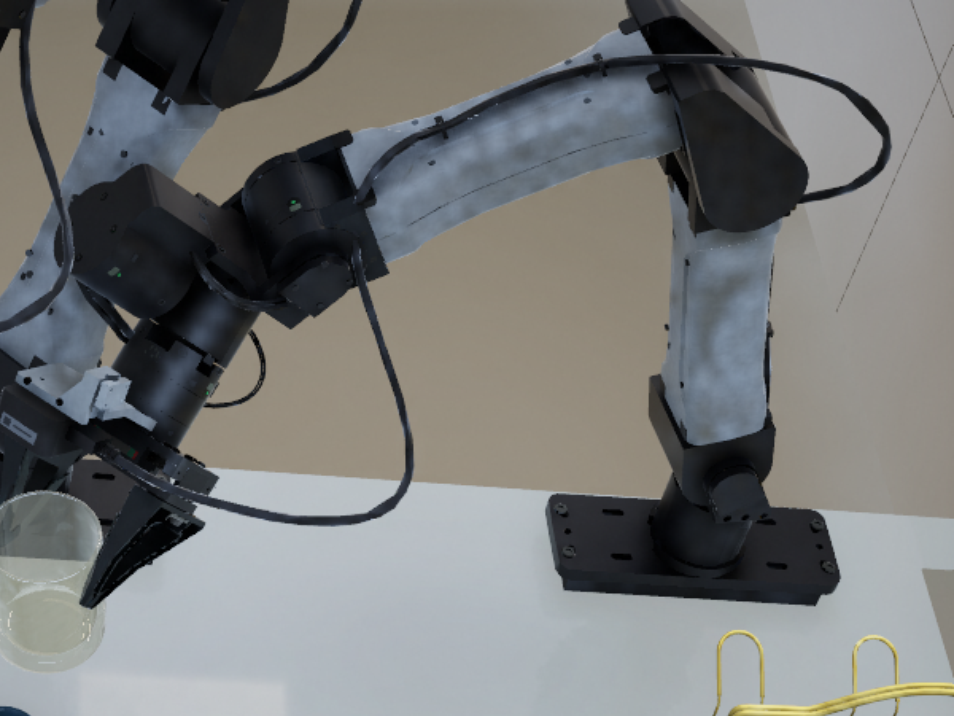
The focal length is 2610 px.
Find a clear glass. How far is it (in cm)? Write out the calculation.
Pixel: (37, 635)
Endpoints: (38, 491), (51, 674)
Apparent size = sqrt((51 - 38)^2 + (674 - 491)^2) = 183 px
Actual size: about 10.7 cm
Depth = focal length * actual size / apparent size = 2610 * 10.7 / 183 = 152.6 cm
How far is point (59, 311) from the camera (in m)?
1.555
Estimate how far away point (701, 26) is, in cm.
147.4
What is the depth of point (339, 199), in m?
1.448
